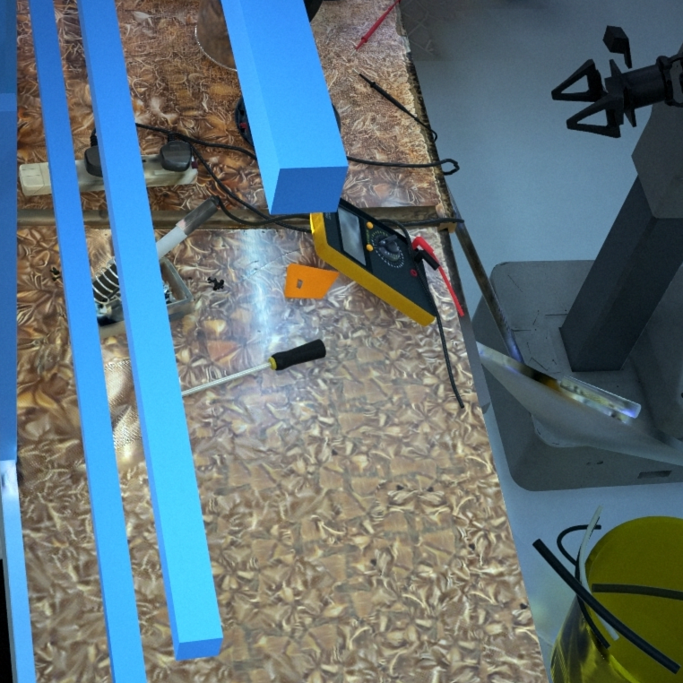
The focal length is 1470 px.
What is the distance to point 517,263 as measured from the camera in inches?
132.96

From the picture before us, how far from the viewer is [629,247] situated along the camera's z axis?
9.574 ft

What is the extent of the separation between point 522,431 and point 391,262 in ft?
3.93

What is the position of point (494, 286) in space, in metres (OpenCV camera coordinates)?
(0.345, -0.125, 3.326)

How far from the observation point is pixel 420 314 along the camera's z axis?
205.6 centimetres

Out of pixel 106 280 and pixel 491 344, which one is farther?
pixel 491 344

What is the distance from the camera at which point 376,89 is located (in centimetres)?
238.3

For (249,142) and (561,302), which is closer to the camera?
(249,142)

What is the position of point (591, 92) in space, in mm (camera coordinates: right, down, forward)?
(383, -382, 2262)

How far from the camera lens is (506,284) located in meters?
3.33

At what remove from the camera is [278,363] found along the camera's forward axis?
201.2 centimetres

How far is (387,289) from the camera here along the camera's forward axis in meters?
2.02

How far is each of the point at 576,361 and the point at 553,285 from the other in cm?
23.2

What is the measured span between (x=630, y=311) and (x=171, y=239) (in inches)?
53.65

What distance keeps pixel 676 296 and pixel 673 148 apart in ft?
1.74

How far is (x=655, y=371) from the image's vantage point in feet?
10.37
